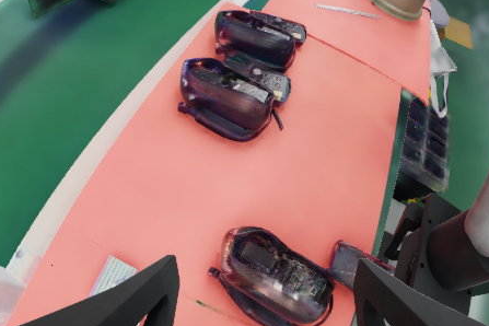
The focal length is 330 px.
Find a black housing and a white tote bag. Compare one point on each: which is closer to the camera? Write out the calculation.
Black housing: pixel (268, 267), depth ≈ 27.0 cm
White tote bag: pixel (439, 67), depth ≈ 86.4 cm
Compare the depths: 27.0 < 86.4
Closer: black housing
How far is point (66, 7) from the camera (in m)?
0.413
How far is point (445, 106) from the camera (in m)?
0.817
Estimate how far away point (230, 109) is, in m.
0.328
